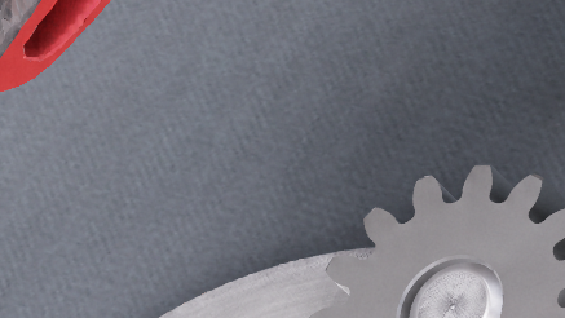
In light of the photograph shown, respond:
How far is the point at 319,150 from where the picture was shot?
764 millimetres

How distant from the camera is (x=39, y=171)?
78.7 cm

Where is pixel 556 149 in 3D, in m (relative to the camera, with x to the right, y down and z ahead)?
(0.038, -0.001, 0.745)

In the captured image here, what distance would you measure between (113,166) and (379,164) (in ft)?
0.146

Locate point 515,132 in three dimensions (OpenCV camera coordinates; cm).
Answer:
(3.2, -0.4, 74.9)

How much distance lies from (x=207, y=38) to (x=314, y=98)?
0.023 metres

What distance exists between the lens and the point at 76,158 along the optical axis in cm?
78.5

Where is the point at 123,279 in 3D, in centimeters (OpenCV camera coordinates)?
(-2.3, 1.7, 77.1)

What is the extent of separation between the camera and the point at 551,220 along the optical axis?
2.289 feet

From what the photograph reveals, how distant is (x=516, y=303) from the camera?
2.278 ft

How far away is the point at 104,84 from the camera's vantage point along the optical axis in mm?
789

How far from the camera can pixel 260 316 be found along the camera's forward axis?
29.35 inches

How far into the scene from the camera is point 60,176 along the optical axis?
78.5 cm

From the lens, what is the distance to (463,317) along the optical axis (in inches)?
27.44
